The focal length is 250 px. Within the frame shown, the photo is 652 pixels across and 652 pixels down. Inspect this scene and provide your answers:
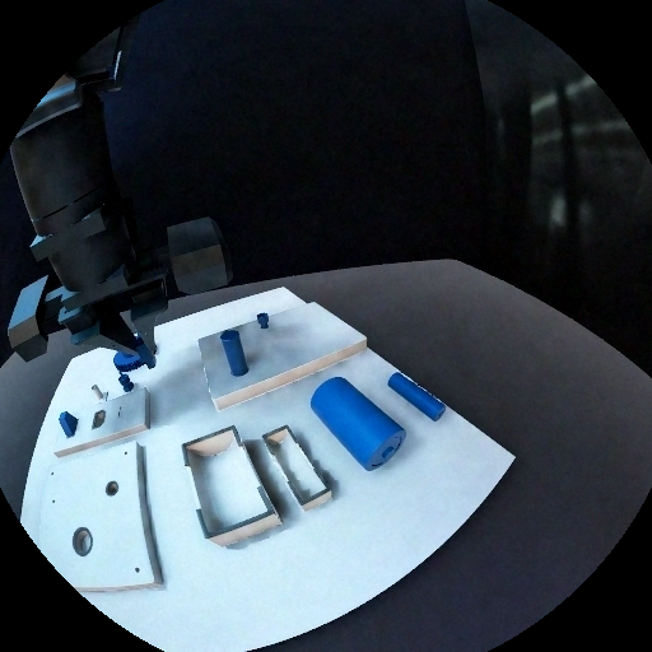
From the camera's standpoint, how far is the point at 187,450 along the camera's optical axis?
0.130 meters

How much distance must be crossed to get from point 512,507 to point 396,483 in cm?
8.2

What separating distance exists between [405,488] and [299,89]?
93.6cm

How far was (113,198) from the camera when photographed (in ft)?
0.298

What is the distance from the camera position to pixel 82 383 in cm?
19.9

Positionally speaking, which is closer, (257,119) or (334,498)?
(334,498)

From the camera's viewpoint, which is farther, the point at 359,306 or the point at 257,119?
the point at 257,119

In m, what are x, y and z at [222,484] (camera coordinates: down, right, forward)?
(0.098, -0.064, 0.124)

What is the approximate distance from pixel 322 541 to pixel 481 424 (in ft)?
0.464

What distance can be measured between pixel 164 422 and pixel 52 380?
0.283 metres

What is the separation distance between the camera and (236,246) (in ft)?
2.382

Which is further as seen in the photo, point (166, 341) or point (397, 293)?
point (397, 293)

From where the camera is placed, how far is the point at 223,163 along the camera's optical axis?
59.2cm

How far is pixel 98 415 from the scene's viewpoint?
0.511 feet

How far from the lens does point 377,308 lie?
33.5cm

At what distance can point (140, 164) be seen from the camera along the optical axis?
0.497m

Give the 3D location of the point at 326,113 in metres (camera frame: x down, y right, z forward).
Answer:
(-0.673, 0.002, 0.596)
